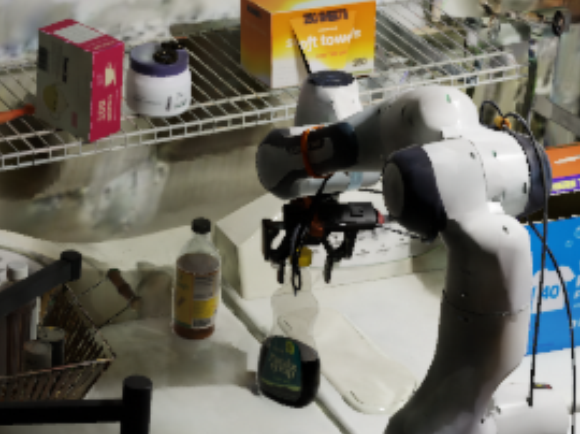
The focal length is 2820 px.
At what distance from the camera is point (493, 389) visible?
3.501 m

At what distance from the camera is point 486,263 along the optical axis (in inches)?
135.27

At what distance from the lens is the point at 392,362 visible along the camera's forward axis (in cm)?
427.2

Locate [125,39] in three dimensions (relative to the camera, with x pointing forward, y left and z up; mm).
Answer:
(4565, 264, 285)

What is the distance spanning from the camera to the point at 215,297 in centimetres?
430.3

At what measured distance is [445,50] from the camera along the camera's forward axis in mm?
4820

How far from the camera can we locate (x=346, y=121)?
3686mm

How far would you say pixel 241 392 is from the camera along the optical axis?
420.3 centimetres

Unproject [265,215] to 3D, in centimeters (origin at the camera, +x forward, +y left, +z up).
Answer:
(446.8, 3.9, 0.2)

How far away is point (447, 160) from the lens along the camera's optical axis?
3.471 meters
